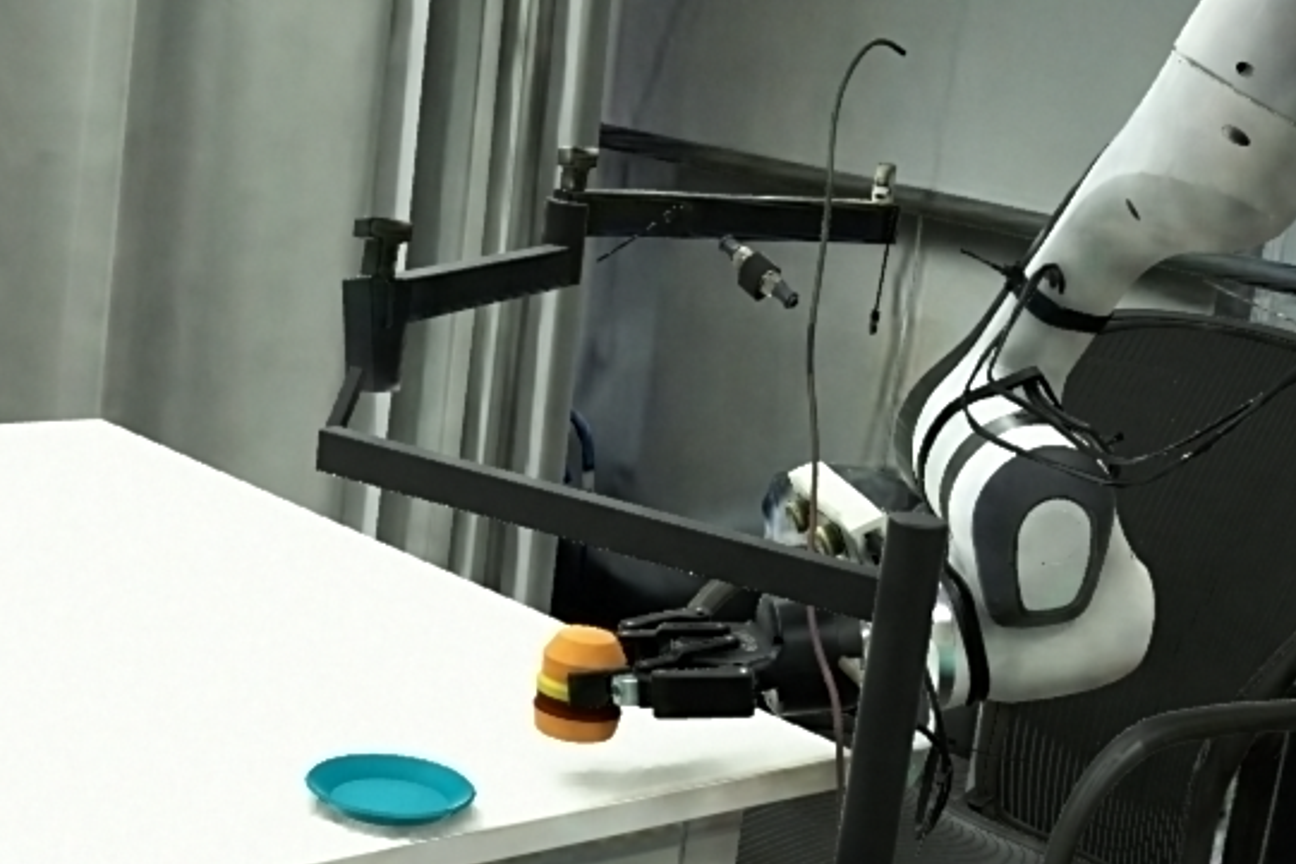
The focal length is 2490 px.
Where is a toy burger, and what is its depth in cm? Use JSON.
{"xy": [559, 716], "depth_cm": 144.5}
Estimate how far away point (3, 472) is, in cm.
198.7
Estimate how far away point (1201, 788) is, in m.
2.43
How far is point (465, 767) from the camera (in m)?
1.48
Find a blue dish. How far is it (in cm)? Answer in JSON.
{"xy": [355, 788], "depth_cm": 141.0}
